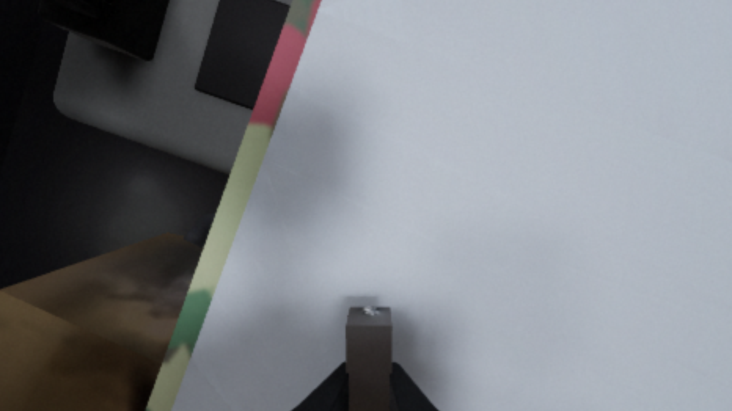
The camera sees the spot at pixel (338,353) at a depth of 4.0 inches.
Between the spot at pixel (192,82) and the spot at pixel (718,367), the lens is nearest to the spot at pixel (718,367).
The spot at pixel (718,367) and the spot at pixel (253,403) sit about 6.3 inches from each other.
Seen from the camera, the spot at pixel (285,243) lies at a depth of 3.9 inches.
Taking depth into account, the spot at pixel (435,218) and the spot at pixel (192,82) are 24.1 inches apart.
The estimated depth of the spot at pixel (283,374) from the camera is 4.1 inches.
